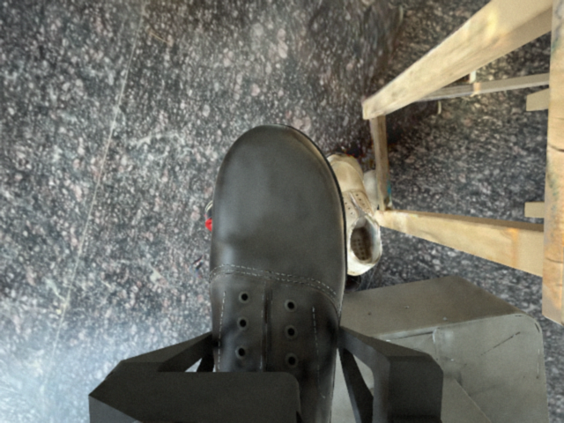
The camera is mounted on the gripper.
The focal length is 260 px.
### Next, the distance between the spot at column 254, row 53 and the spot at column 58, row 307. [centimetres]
89.4 centimetres

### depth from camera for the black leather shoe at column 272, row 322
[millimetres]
144 millimetres

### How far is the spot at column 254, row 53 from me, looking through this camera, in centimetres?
66.5 centimetres

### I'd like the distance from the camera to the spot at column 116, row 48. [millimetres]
672 millimetres

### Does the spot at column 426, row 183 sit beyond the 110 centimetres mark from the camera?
no

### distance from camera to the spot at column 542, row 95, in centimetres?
62.0 centimetres

